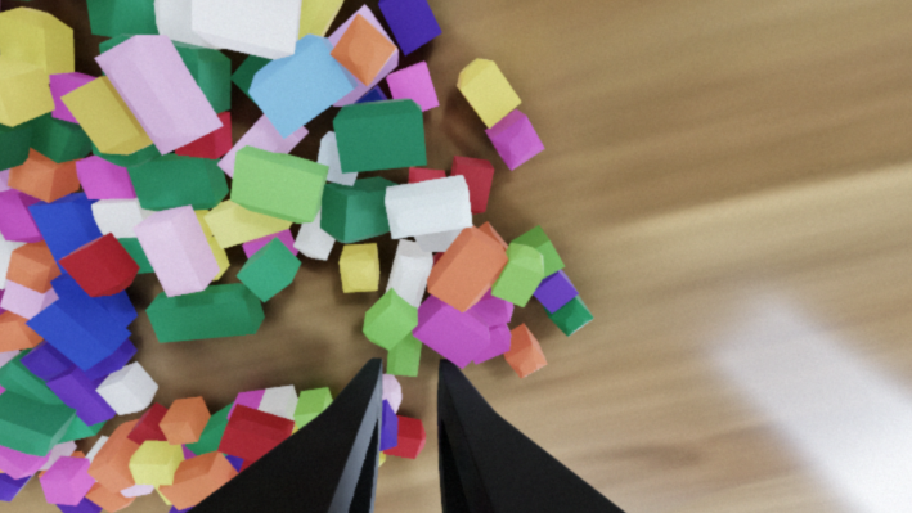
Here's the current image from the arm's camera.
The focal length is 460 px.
Along the camera's viewing axis, the spot at (874, 291) is 123 mm out.
Relative to the jaws and in their own frame, the spot at (881, 511) is 170 mm to the right, 75 mm down and 13 mm forward.
The fingertips would draw level with the spot at (637, 423) after a forward move of 12 mm.
With the gripper as reference, the spot at (637, 423) sits to the right.
The up/down move of the end effector in its own frame that lines it up with the spot at (637, 423) is 30 mm down.
Getting the TCP in line with the spot at (874, 291) takes 125 mm to the right and 17 mm up.
